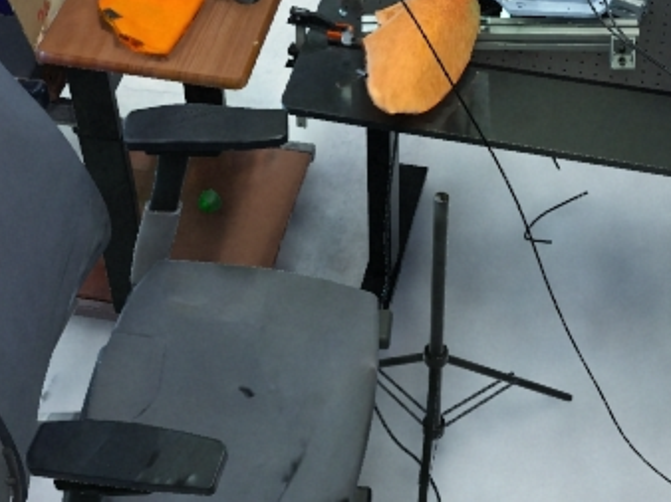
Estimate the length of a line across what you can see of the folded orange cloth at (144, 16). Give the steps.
Actual size ~ 15.7 cm
Opposite edges: (99, 4), (188, 28)
Size in pixels = sqrt((188 - 99)**2 + (28 - 4)**2) = 92 px
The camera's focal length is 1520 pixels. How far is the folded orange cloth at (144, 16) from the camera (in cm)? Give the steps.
Distance from the camera = focal length * actual size / size in pixels = 1520 * 15.7 / 92 = 259.4 cm
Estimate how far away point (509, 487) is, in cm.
275.5
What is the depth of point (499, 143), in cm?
234.6
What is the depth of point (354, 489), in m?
2.172
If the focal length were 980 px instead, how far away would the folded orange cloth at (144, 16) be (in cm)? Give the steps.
Distance from the camera = focal length * actual size / size in pixels = 980 * 15.7 / 92 = 167.2 cm
